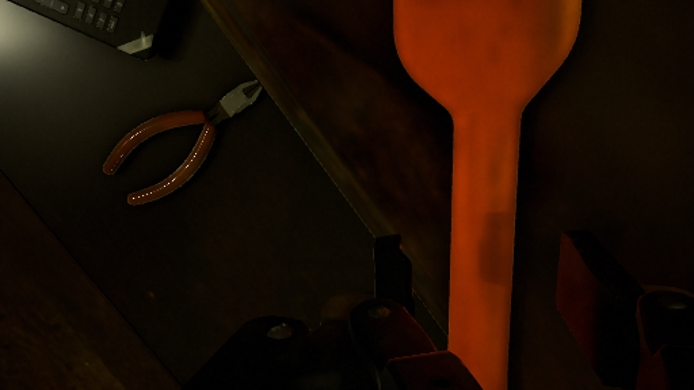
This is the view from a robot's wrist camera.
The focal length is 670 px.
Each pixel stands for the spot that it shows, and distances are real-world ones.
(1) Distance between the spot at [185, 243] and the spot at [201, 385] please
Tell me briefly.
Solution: Around 39.6 centimeters, point to point.
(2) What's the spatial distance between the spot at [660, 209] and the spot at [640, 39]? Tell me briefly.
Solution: Somewhere around 5.4 centimeters.
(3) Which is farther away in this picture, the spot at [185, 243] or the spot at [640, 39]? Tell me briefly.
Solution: the spot at [185, 243]
